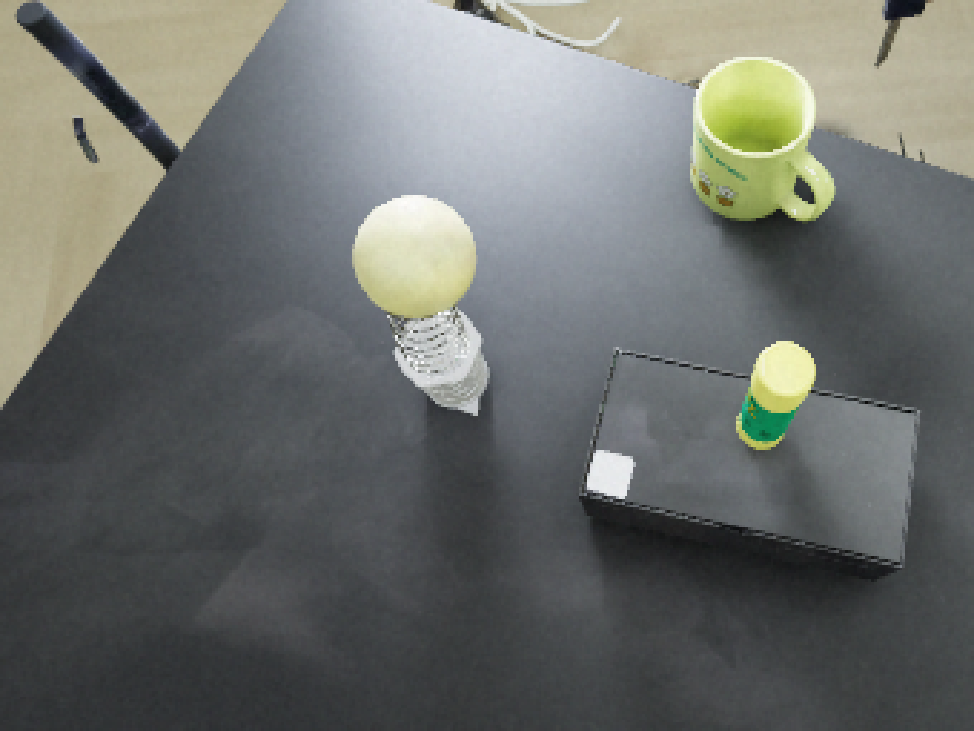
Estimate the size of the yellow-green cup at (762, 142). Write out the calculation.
True size ≈ 12.0 cm
Opposite edges: (762, 58), (762, 217)
Apparent size = 217 - 58 = 159 px
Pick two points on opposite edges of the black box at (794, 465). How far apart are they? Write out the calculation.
True size ≈ 19.6 cm
Opposite edges: (598, 424), (907, 489)
Apparent size = √((907 - 598)² + (489 - 424)²) = 316 px
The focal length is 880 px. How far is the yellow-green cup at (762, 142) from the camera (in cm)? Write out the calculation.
Depth = focal length × true size / apparent size = 880 × 12.0 / 159 = 66.4 cm
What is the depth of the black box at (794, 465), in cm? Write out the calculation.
Depth = focal length × true size / apparent size = 880 × 19.6 / 316 = 54.6 cm
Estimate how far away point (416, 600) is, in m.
0.604
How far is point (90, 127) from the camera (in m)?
1.671
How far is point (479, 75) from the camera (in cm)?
76.8
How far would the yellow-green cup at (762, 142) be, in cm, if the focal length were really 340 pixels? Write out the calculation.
Depth = focal length × true size / apparent size = 340 × 12.0 / 159 = 25.7 cm
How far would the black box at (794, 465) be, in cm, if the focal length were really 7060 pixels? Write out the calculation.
Depth = focal length × true size / apparent size = 7060 × 19.6 / 316 = 437.9 cm
